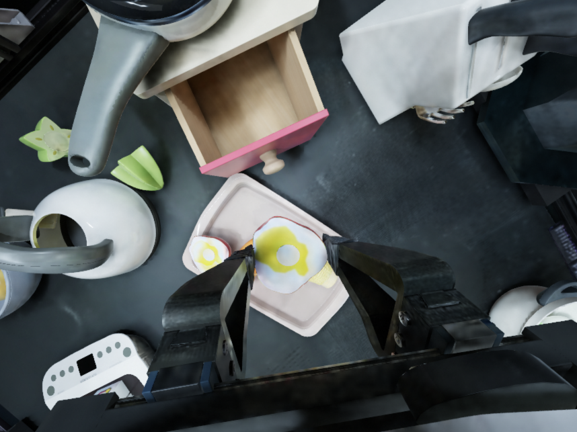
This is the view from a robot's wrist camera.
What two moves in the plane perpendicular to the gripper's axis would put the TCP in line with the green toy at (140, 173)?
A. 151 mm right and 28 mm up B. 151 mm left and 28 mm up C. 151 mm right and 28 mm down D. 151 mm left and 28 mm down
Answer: B
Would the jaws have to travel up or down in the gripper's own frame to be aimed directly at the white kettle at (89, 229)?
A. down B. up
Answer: A
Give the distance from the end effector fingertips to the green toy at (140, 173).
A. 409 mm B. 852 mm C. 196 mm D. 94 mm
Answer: C
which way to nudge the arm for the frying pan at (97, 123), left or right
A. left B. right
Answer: A
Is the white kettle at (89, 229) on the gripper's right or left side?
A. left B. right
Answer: A
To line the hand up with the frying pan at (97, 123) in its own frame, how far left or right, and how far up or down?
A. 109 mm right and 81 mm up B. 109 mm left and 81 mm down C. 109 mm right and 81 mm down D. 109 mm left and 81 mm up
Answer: D
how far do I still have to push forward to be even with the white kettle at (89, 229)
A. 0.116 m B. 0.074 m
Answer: B
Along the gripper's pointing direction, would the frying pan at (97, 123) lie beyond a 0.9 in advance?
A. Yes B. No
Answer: B
